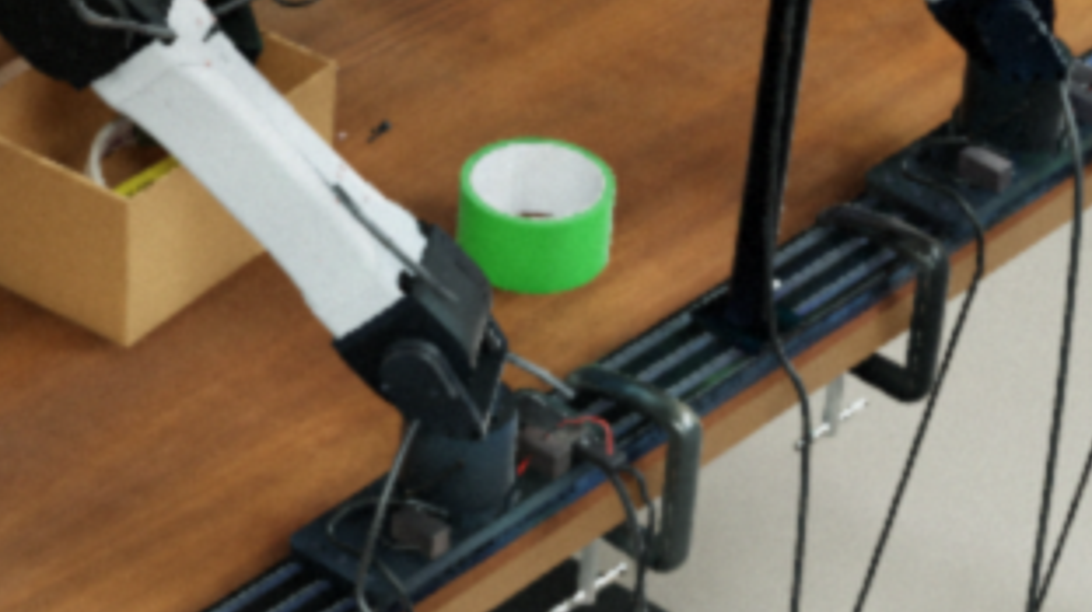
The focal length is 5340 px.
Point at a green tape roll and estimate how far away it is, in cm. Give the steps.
Pixel: (544, 183)
Edge pixels: (458, 208), (612, 222)
Span in pixels = √((612 − 458)² + (222 − 208)²) = 155 px
True span ≈ 8.9 cm
Distance = focal length × true span / span in pixels = 5340 × 8.9 / 155 = 306.6 cm
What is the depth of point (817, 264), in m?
3.102
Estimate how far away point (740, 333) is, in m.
3.032
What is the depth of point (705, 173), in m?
3.211
